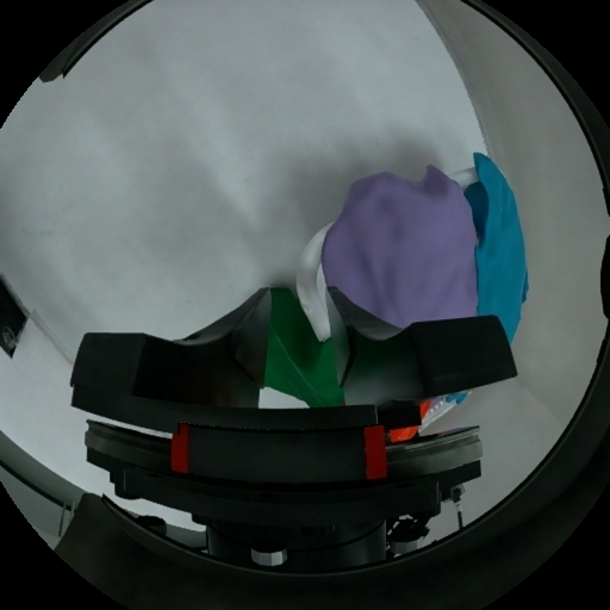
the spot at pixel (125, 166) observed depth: 163 mm.
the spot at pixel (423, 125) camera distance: 221 mm.
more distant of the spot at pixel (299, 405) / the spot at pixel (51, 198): The spot at pixel (299, 405).
